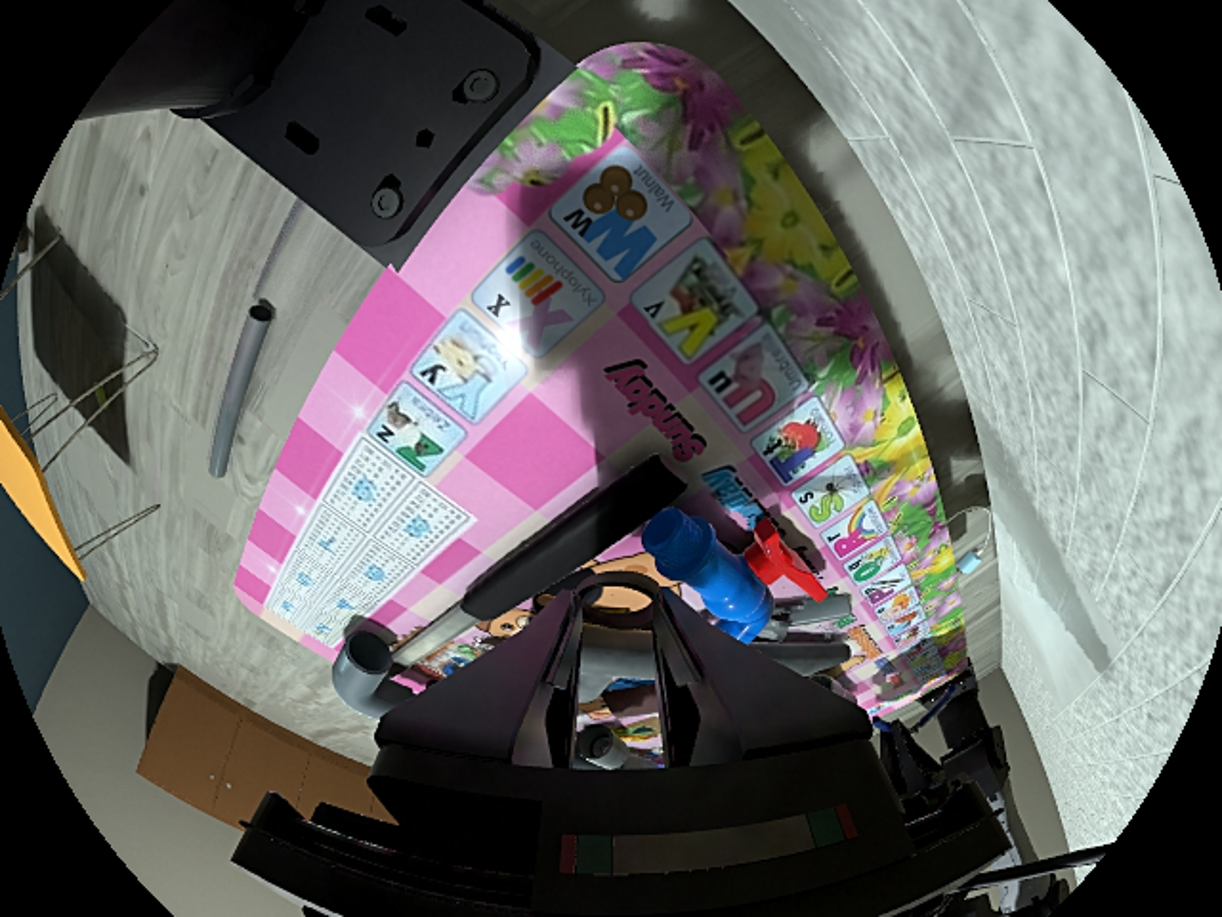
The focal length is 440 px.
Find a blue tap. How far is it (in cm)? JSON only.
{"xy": [718, 574], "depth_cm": 15.9}
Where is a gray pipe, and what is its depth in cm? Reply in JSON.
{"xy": [239, 363], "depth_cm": 38.4}
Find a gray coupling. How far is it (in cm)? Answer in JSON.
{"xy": [617, 757], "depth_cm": 30.1}
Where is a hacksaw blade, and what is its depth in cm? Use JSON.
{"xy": [501, 597], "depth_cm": 18.6}
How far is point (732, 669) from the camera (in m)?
0.07
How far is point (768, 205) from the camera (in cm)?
10.4
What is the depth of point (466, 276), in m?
0.12
